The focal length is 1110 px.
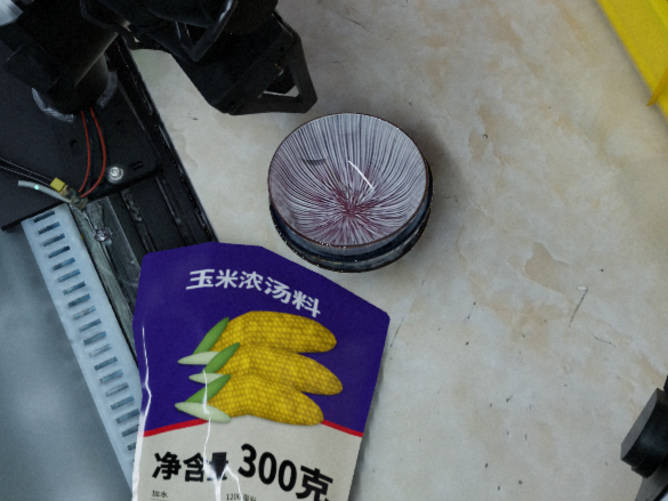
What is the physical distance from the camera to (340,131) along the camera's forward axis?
826 millimetres

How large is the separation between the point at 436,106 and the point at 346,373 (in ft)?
0.782

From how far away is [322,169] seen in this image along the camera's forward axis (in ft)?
2.748

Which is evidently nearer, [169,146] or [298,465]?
[298,465]

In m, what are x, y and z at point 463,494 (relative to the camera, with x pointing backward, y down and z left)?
(-0.801, 0.174, -0.091)

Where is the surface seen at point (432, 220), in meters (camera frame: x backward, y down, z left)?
(-0.874, -0.023, -0.076)

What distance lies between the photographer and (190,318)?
2.668ft

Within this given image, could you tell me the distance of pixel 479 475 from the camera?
2.645 ft

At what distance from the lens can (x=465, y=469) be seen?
2.649 feet

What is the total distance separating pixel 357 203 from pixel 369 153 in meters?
0.039

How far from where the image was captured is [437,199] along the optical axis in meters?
0.880

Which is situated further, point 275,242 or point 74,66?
point 275,242

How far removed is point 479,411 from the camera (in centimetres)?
82.2

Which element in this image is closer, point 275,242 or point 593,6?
point 275,242

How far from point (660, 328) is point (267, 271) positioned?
296 millimetres

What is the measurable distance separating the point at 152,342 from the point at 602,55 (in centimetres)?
43.5

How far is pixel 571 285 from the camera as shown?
858 millimetres
